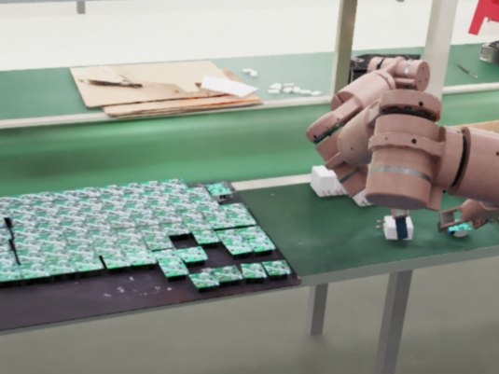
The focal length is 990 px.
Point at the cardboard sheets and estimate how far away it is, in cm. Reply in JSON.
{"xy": [179, 79], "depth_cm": 259.3}
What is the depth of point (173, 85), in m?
2.556
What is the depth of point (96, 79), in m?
2.546
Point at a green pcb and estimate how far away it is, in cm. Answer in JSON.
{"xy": [136, 258], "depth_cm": 179.9}
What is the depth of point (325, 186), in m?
2.106
